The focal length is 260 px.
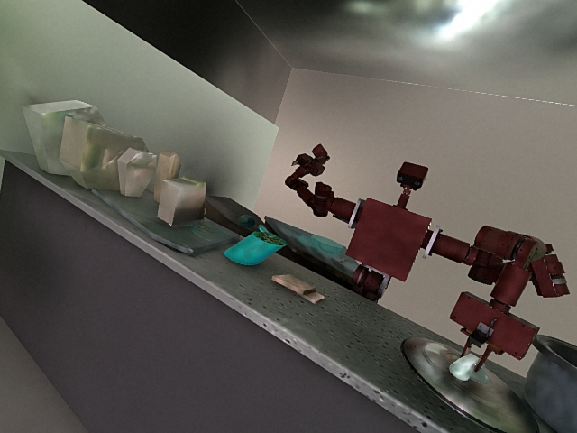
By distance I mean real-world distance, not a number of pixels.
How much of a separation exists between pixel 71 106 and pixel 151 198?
1.875 feet

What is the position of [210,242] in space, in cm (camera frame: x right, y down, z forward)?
(-31.9, 10.4, 106.0)

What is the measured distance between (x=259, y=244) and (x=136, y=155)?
797 millimetres

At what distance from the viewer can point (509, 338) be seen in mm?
577

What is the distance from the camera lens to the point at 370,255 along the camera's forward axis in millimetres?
1251

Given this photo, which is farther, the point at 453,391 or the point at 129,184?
the point at 129,184

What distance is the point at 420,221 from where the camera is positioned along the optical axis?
3.782 feet

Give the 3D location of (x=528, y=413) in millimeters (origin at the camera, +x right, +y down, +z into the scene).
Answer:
(509, 419, 579)

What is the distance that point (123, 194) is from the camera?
4.258ft

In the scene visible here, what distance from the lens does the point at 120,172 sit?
1267mm

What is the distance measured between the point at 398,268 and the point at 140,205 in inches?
48.03

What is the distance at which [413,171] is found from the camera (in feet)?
3.81

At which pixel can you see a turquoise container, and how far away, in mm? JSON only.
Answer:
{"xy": [245, 254], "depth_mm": 974}

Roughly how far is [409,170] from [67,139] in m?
1.57

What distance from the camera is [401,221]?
118.9 centimetres

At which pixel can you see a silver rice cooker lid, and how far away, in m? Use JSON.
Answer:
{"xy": [491, 406], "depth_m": 0.546}

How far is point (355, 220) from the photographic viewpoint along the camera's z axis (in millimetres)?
1334

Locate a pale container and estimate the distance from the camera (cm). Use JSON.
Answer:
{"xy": [181, 192], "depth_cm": 104.3}

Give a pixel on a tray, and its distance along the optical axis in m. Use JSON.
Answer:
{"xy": [196, 242], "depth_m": 1.007}

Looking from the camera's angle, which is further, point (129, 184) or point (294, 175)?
point (294, 175)

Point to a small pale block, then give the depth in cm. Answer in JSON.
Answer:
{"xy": [135, 172], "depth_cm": 127.5}

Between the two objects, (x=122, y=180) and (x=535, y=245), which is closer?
(x=535, y=245)
